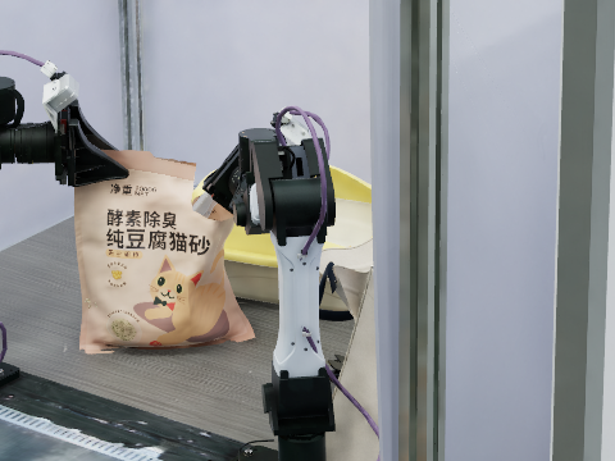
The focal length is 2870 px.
Distance from the pink plastic bag seen at (160,240) to pixel (33,293)? Report lengths in cm. Format: JSON
Answer:
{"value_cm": 33}
pixel (581,396) further from lens than the pink plastic bag seen at (160,240)
Format: JSON
Answer:
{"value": false}
Work out how far pixel (288,109) is from pixel (581,396). Report lengths in cm. Format: JSON
Answer:
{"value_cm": 70}
Could you estimate how far pixel (44,69) is from the camera? Report lengths in cm. Format: JSON
Answer:
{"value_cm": 401}
How far back from the lens is pixel (33,293)? Report lengths in cm. Format: JSON
Answer:
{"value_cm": 434}
Work out how far pixel (228,327) is from the camera's viewpoint. Report lengths in cm. Format: JSON
Answer:
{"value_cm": 417}
How much is the distance from pixel (370,378) to pixel (123,26)? Report lengths in cm. Format: JSON
Answer:
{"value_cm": 119}
Pixel (370,378) or pixel (123,26): which one is farther away from the camera? Format: JSON
Answer:
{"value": "pixel (123,26)"}
